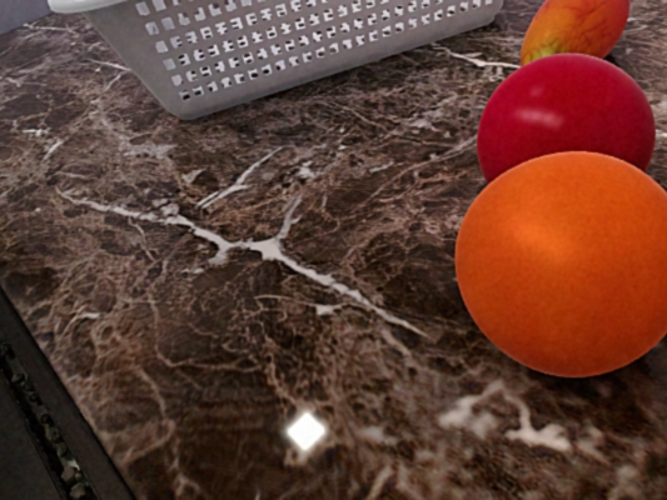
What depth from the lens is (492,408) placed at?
0.192m

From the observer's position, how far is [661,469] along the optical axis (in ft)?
0.540

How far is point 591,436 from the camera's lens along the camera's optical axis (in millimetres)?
177

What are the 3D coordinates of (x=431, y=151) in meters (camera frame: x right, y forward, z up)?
(0.058, 0.318, 0.058)

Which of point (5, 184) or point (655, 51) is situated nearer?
point (655, 51)

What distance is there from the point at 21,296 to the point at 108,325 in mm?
69

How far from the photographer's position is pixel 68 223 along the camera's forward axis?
13.73 inches

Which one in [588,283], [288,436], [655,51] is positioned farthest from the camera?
[655,51]

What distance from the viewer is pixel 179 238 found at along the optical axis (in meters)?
0.310

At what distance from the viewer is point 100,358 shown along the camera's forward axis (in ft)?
0.834

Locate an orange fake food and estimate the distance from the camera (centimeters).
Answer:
(537, 269), 15.4 centimeters

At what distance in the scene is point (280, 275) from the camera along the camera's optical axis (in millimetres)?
268

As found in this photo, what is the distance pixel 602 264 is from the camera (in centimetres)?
14.8

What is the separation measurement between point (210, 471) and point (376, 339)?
0.081 m

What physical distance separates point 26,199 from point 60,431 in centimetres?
21.5

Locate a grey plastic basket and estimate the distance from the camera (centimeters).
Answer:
(122, 26), 34.6 centimeters

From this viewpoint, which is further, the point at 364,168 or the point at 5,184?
the point at 5,184

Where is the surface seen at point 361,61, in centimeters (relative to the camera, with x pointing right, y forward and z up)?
(2.2, 42.4, 14.7)

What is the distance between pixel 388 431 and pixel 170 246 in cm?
17.1
